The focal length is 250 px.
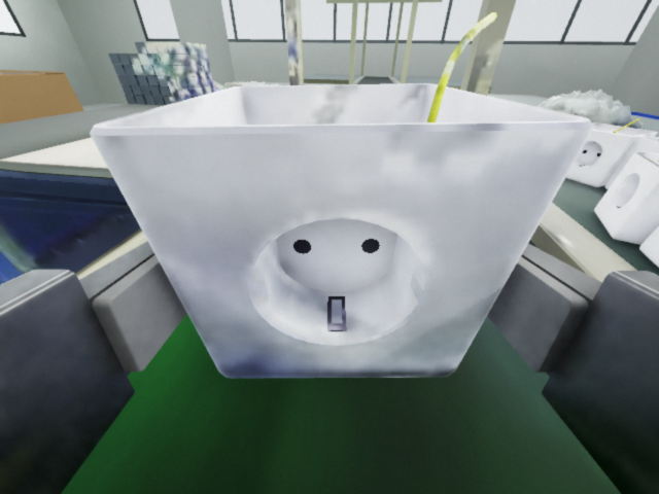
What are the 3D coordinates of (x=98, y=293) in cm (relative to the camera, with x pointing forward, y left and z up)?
(4.3, 4.0, -0.8)

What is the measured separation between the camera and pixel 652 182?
0.780 feet

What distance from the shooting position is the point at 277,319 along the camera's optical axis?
0.06 meters

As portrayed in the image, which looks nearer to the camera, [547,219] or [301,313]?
[301,313]

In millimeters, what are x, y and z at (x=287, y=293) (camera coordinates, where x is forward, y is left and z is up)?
(72, 12, -13)

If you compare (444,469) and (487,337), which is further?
(487,337)

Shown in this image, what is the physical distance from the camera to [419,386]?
0.539 feet

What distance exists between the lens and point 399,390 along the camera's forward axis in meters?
0.16

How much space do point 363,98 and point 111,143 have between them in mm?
87

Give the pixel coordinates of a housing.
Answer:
[269, 272]

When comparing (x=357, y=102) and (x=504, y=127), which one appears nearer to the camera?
(x=504, y=127)

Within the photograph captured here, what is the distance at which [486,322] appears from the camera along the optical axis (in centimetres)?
20.6

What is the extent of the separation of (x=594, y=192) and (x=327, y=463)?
19.72 inches

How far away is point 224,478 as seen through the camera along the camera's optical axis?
127mm

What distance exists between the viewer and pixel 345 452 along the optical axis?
13.6cm

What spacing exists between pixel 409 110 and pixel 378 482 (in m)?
0.17

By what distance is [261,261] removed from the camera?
0.05m

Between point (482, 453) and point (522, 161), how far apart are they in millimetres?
169
